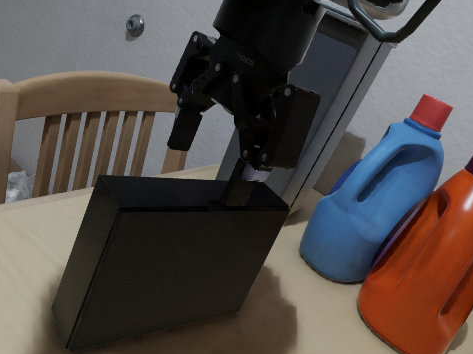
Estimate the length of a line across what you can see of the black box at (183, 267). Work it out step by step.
Actual size ≈ 19.7 cm
Endpoints: (67, 262), (259, 271)
Apparent size = √((259 - 67)² + (271 - 262)²) = 192 px
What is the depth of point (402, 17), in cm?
88.3
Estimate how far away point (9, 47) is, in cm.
154.9
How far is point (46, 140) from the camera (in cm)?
66.3
